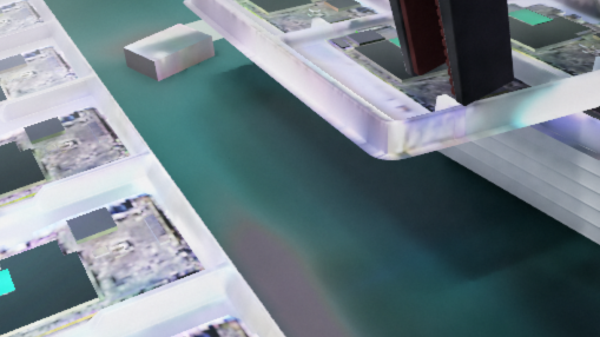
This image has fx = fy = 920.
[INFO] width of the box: 5.5 cm.
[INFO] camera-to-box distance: 58.3 cm.
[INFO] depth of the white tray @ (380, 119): 34.9 cm.
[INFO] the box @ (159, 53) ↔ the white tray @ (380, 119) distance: 25.7 cm.
